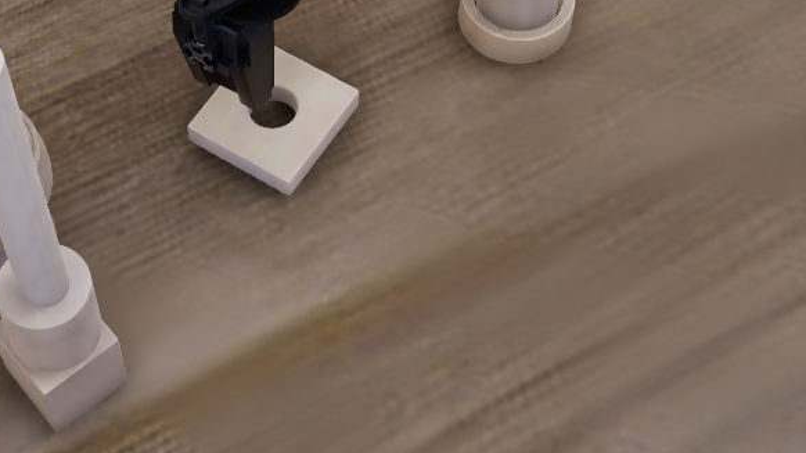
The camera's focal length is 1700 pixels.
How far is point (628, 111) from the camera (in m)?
0.60
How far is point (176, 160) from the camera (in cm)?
59.6
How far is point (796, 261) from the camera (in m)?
0.57
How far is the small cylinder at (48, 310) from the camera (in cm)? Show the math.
Physical span ≈ 2.8 cm
Edges: (4, 323), (96, 298)
Span in the image = √((96 - 4)² + (323 - 298)²) = 95 px
Distance = focal length · physical span / span in the image = 1700 · 2.8 / 95 = 50.1 cm
